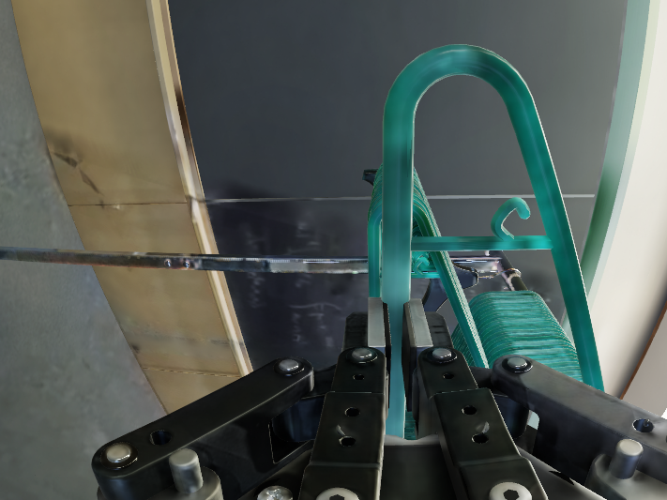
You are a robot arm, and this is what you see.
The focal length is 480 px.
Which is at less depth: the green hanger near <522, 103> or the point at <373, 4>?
The green hanger near <522, 103>
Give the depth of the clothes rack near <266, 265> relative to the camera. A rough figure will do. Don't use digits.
Eighty-four centimetres
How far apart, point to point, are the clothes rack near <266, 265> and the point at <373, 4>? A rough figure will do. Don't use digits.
Ninety-three centimetres
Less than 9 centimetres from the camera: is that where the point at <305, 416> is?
No
